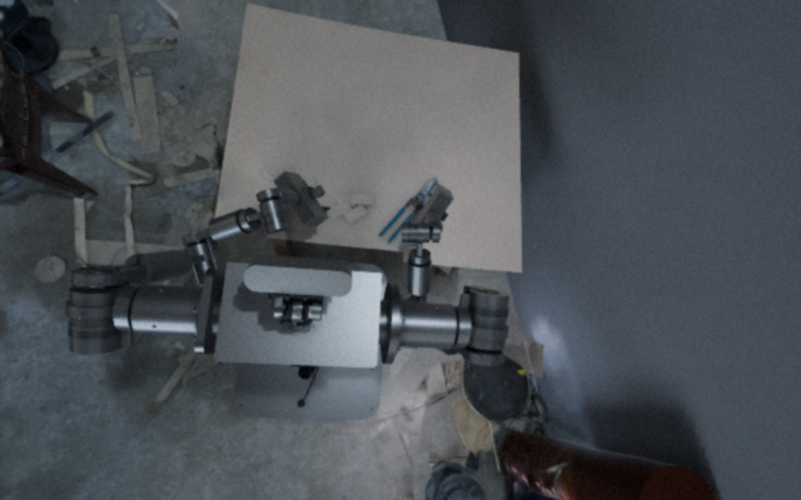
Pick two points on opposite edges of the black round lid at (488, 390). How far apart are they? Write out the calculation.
Real size ≈ 32.0 cm
Endpoints: (467, 397), (527, 380)
Size in pixels = √((527 − 467)² + (397 − 380)²) = 62 px
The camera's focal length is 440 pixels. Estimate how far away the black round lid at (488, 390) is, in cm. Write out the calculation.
Depth = focal length × real size / size in pixels = 440 × 32.0 / 62 = 227.1 cm
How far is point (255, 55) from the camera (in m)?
1.45
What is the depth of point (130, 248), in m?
2.02
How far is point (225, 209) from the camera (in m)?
1.33
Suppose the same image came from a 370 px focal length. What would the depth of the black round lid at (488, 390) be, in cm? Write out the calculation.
Depth = focal length × real size / size in pixels = 370 × 32.0 / 62 = 191.0 cm
